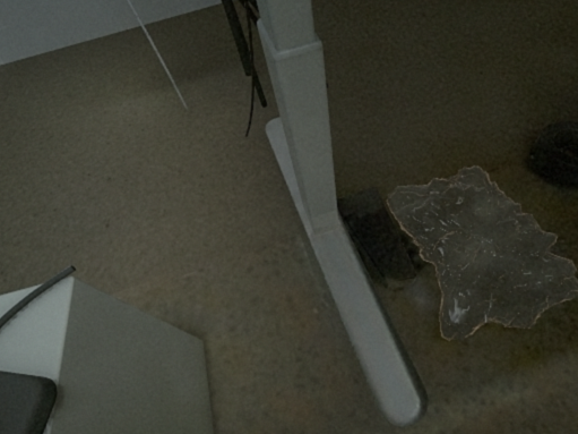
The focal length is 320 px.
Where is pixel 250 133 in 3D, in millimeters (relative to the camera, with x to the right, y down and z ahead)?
(-96, -215, 823)

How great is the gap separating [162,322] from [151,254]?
272 millimetres

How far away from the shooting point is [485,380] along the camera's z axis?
0.455 m

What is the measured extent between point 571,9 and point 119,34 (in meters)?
1.504

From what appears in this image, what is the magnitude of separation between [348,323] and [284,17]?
0.422m

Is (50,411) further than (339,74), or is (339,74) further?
(339,74)

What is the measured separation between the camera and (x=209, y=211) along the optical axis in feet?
2.339

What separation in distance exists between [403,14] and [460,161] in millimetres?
632

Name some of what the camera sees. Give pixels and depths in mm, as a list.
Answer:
- jagged grey sheet (514, 269): 456 mm

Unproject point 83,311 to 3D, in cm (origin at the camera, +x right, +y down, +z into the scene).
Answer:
(-18.6, 8.5, 30.5)

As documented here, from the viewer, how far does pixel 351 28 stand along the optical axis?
100.0cm

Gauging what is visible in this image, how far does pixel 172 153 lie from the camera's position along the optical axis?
832 millimetres

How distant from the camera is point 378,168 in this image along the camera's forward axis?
2.272ft

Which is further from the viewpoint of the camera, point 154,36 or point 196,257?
point 154,36

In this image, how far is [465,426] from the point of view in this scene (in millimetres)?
432

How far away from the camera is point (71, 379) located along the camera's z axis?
27.2cm

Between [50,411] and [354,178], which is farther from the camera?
[354,178]

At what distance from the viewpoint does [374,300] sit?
0.511 metres
